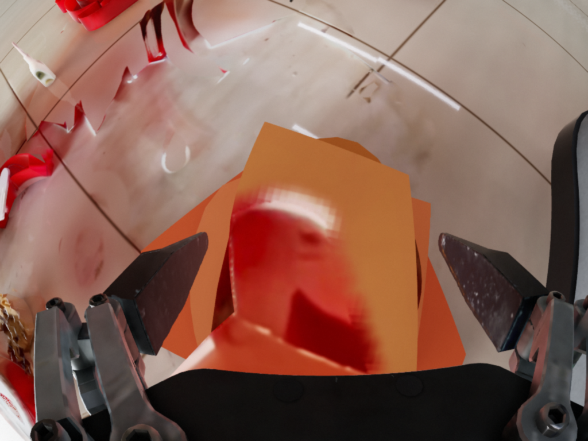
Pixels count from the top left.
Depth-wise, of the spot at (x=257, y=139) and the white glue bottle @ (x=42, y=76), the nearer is the spot at (x=257, y=139).
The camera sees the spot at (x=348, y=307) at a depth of 12.1 centimetres.
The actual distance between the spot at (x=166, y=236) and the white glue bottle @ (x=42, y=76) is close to 43.5 centimetres.
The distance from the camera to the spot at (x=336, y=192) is 13.3 centimetres.
